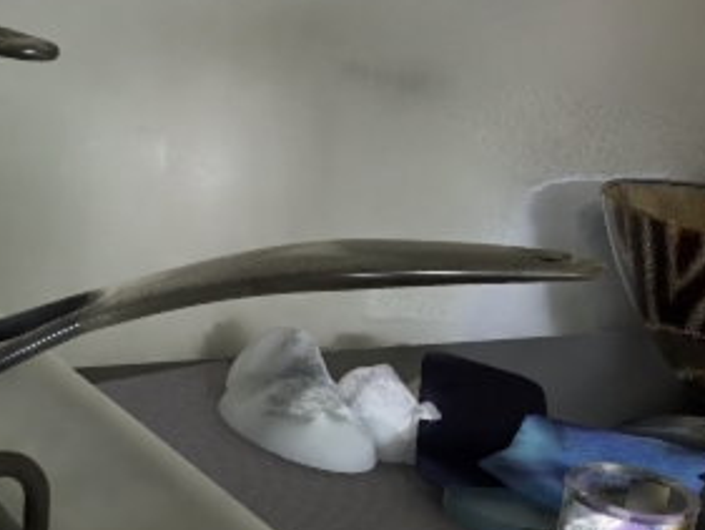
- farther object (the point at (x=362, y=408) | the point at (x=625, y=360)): The point at (x=625, y=360).
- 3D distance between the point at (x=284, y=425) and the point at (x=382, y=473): 7.6 centimetres.
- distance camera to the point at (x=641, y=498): 89.1 centimetres.
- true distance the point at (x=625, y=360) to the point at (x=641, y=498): 49.5 centimetres.
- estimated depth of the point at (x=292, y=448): 97.7 centimetres.
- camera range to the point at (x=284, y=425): 98.8 centimetres.
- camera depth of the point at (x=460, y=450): 97.3 centimetres.
